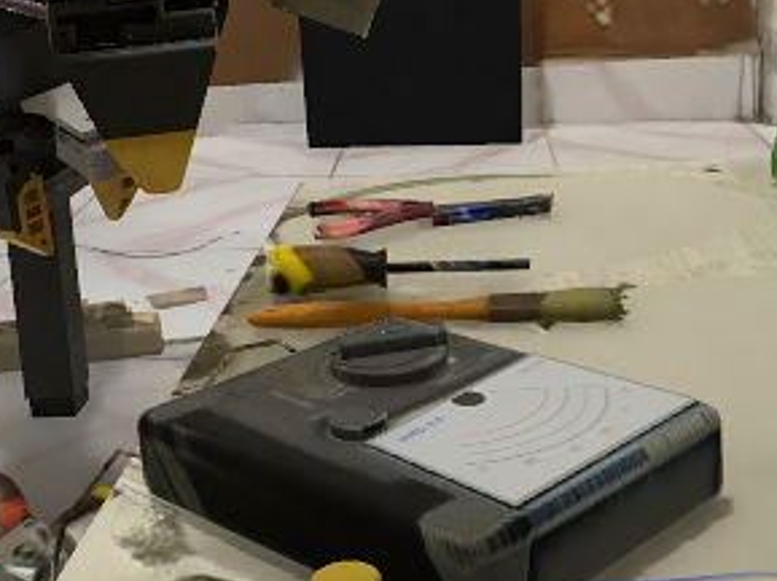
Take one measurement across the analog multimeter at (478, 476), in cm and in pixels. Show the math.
Actual size ≈ 17.1 cm
Edges: (185, 394), (666, 529)
Size in pixels = √((666 - 185)² + (529 - 394)²) = 500 px
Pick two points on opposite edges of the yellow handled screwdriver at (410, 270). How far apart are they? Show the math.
Actual size ≈ 13.5 cm
Edges: (266, 270), (518, 270)
Size in pixels = 518 - 266 = 252 px
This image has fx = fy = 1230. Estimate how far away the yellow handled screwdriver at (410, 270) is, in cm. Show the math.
Depth = focal length × actual size / size in pixels = 1230 × 13.5 / 252 = 65.9 cm
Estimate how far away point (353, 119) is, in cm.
186.2
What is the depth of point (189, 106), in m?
0.472
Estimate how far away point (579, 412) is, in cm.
40.4
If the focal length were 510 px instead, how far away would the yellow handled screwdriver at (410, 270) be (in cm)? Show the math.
Depth = focal length × actual size / size in pixels = 510 × 13.5 / 252 = 27.3 cm
